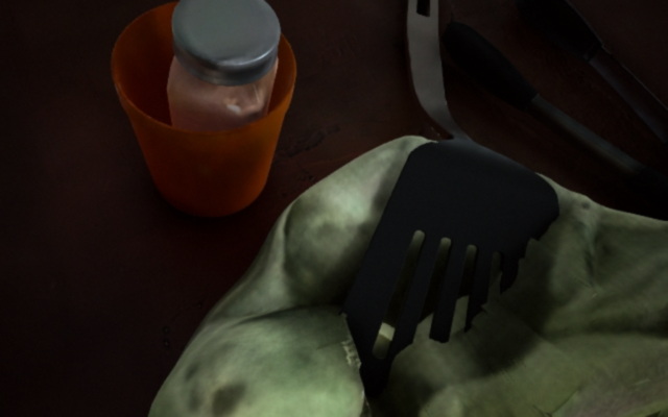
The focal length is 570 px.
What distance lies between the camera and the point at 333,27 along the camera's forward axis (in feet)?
1.267

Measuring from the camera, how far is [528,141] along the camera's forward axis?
14.30 inches

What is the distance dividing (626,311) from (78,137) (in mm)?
277

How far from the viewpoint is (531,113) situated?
1.176ft

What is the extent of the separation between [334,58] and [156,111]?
0.428 feet

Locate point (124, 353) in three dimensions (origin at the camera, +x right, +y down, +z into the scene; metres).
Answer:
(-0.095, 0.066, 0.259)

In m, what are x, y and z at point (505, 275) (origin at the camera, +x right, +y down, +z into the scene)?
(0.064, 0.025, 0.210)

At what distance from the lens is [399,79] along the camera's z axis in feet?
1.220

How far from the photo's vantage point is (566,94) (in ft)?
1.279

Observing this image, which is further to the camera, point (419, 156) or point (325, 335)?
point (419, 156)

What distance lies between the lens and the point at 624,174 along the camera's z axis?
0.344 metres

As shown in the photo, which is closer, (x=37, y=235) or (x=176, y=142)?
(x=176, y=142)

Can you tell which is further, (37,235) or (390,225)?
(37,235)

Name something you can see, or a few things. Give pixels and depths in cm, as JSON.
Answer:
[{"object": "kitchen utensils", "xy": [478, 59], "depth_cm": 36.0}, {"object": "black slotted spatula", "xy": [486, 180], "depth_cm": 21.5}]

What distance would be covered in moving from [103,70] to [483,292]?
257mm

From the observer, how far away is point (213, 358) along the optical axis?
14.6 centimetres

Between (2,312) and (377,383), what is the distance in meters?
0.179

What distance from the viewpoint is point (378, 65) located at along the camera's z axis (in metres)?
0.375
